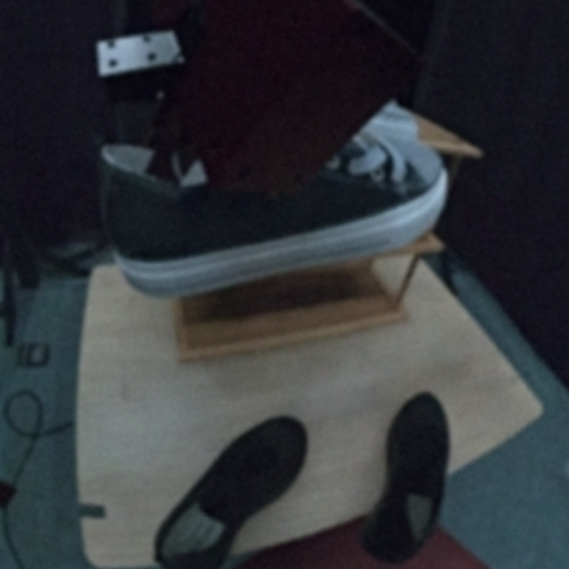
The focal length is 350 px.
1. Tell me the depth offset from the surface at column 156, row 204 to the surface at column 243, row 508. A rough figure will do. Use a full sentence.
The surface at column 243, row 508 is more remote from the camera than the surface at column 156, row 204 by 17 cm.
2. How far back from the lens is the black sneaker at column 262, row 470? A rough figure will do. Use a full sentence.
From the viewpoint of this photo, the black sneaker at column 262, row 470 is 37 cm away.
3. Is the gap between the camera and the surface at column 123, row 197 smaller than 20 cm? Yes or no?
yes
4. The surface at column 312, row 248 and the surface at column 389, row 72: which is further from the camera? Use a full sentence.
Between the surface at column 312, row 248 and the surface at column 389, row 72, the one lying at greater depth is the surface at column 312, row 248.
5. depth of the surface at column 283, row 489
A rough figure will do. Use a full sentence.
The range from the camera to the surface at column 283, row 489 is 41 cm.
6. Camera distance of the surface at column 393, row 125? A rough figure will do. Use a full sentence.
The surface at column 393, row 125 sits 36 cm from the camera.
